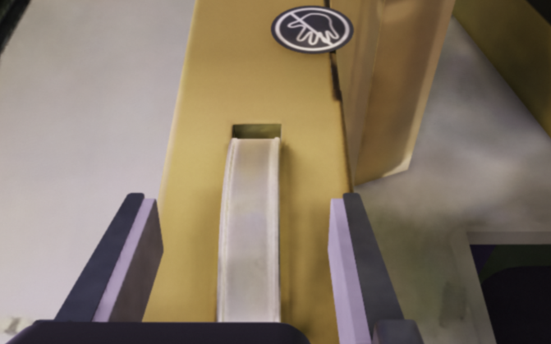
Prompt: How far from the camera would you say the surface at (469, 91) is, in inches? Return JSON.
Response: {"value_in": 26.8}

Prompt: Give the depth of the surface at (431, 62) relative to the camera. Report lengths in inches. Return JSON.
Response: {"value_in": 18.6}

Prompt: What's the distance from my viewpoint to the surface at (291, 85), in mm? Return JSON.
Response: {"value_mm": 221}

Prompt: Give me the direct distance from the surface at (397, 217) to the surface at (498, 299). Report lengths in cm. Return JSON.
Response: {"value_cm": 40.8}

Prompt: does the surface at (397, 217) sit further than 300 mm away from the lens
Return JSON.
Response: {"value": true}

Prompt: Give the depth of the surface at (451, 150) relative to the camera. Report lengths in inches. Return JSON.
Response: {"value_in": 24.1}

